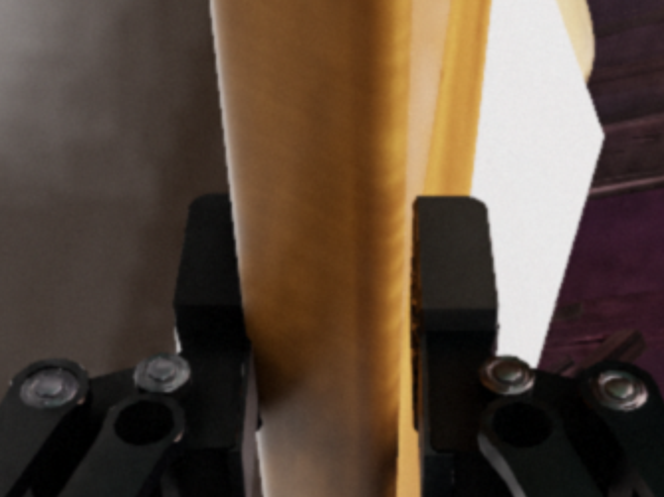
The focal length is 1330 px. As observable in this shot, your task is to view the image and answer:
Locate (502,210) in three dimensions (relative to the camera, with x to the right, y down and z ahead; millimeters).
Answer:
(61, -14, 476)

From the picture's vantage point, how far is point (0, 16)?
0.856 ft

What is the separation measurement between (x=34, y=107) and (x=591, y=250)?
1448 mm

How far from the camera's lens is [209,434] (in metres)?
0.121

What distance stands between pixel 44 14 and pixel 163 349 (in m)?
0.076

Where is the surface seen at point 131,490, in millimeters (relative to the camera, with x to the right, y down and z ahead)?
(-17, 20, 113)

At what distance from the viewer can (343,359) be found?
0.395 feet

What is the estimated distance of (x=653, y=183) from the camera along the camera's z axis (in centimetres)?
154.4

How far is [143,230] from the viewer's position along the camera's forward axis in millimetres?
292

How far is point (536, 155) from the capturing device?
0.515 metres

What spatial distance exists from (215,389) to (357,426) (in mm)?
14

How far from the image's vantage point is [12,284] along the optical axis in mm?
254

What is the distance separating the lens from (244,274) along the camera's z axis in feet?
0.404

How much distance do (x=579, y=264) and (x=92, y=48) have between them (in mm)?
1444

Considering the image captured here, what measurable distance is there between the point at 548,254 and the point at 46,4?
28.2cm

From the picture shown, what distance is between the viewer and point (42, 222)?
264 mm

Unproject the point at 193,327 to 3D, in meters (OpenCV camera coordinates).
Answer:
(-0.014, 0.008, 0.132)

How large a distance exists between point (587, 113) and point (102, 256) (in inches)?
13.63
